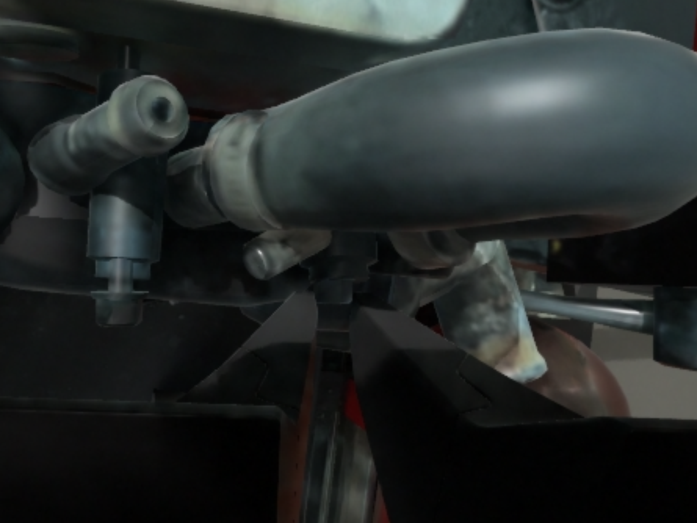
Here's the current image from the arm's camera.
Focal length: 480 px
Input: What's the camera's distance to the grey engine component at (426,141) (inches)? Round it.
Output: 2 in
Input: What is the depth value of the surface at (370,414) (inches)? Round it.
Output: 4 in
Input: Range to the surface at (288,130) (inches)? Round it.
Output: 3 in
